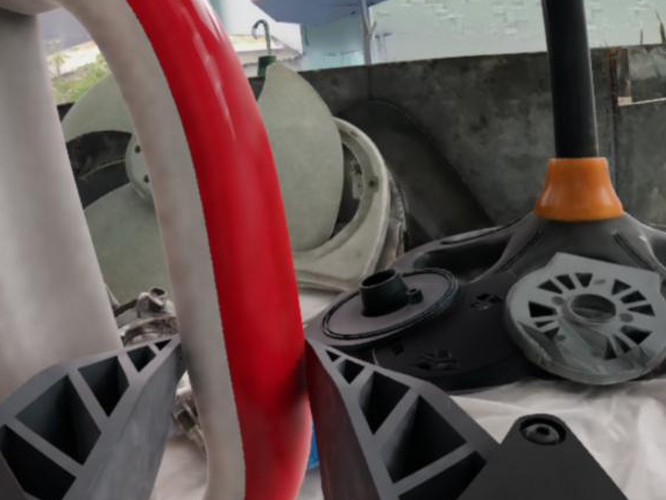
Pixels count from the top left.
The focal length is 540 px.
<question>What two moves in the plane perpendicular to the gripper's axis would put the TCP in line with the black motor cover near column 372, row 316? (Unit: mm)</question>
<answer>Right 86mm, then down 122mm.</answer>
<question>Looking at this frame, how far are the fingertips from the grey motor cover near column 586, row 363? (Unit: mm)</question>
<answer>271mm.</answer>
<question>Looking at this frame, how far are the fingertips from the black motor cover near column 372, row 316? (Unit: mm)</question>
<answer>321mm.</answer>
